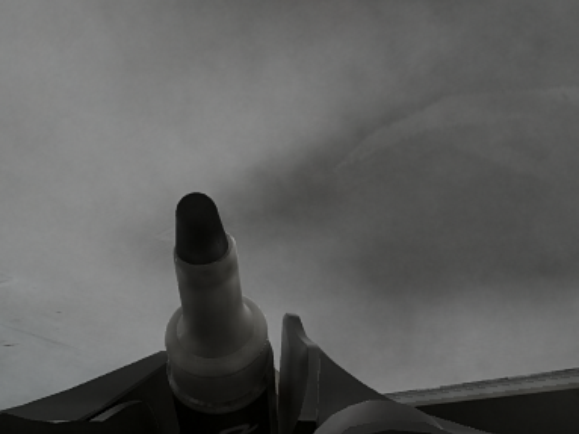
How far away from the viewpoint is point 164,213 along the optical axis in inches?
7.21

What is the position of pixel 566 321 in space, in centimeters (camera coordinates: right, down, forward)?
(9.8, 3.7, 20.5)

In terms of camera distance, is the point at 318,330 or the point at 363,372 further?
the point at 363,372

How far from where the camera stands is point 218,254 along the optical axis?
0.208ft

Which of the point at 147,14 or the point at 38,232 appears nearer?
the point at 147,14

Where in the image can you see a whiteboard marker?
[218,318]

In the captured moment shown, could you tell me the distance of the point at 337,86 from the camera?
0.418ft

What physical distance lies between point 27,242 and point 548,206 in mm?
176

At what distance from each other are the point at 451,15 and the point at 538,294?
117 millimetres

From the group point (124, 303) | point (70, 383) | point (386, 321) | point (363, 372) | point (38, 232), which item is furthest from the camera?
point (70, 383)

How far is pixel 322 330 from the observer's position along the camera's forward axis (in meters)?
0.243

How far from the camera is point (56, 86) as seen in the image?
0.141 m

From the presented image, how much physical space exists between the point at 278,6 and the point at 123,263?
5.29 inches

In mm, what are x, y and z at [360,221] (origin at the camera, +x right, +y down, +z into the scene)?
(21, 1, 171)

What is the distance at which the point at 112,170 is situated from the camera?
0.167 metres

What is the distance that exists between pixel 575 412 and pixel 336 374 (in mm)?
936

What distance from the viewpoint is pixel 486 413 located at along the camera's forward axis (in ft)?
3.143

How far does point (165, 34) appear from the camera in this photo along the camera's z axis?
12.2 cm
